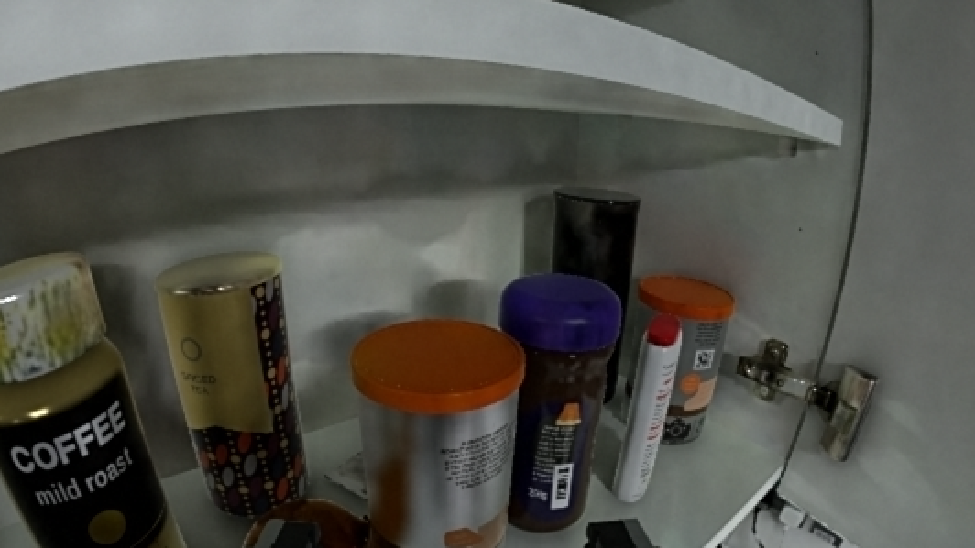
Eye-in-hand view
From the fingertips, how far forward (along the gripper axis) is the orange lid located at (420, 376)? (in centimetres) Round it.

7 centimetres

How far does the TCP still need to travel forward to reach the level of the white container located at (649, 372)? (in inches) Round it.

6 inches

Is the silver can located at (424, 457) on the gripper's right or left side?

Left

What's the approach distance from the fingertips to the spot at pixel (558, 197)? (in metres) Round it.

0.27 metres

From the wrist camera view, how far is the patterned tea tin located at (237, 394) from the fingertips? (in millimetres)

173 millimetres

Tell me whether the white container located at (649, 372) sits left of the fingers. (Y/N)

N

